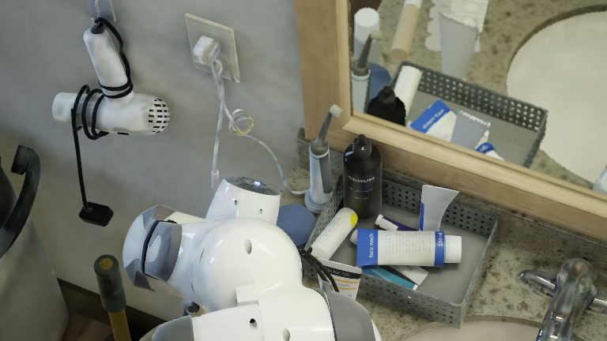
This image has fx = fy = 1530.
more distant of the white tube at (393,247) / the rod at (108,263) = rod
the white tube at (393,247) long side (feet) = 0.4
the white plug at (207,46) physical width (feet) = 0.1
